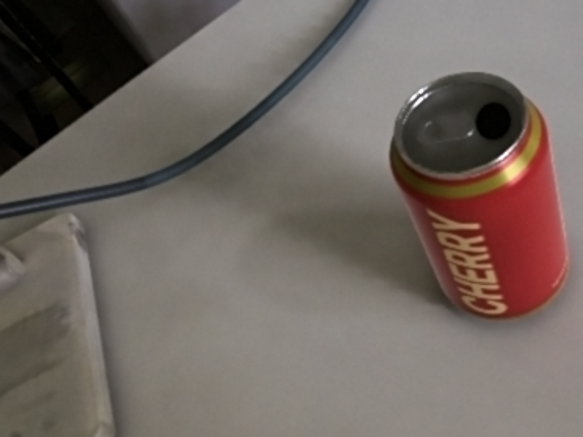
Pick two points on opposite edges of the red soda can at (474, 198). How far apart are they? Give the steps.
True size ≈ 6.1 cm
Endpoints: (409, 211), (556, 182)
Apparent size = sqrt((556 - 409)^2 + (211 - 182)^2) = 150 px
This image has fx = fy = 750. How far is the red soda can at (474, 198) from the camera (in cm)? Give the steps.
Depth = focal length * true size / apparent size = 750 * 6.1 / 150 = 30.5 cm
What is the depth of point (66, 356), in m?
0.444
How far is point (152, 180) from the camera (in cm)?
45.5
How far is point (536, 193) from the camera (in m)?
0.301
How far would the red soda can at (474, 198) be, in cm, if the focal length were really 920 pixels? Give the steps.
Depth = focal length * true size / apparent size = 920 * 6.1 / 150 = 37.4 cm
